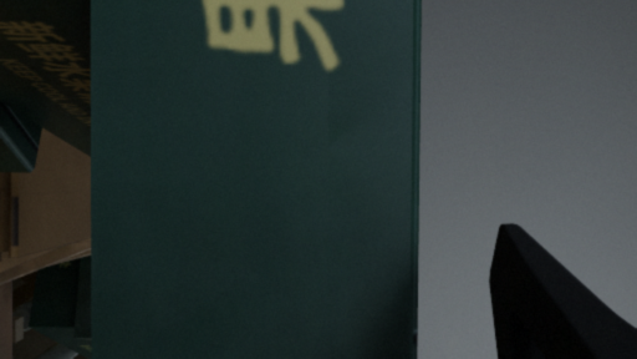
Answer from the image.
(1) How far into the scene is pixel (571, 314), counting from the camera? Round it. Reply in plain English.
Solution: It's 0.10 m away.
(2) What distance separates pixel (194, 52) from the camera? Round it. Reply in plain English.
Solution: Roughly 0.15 m from the viewpoint.
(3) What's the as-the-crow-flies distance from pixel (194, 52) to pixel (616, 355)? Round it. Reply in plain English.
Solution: I'd say 0.10 m.
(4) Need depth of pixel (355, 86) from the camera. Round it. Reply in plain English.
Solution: Somewhere near 0.15 m.
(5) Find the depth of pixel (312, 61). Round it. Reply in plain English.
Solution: Somewhere near 0.15 m.
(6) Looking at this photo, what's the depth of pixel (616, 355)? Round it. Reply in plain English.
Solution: Pixel (616, 355) sits about 0.09 m away.
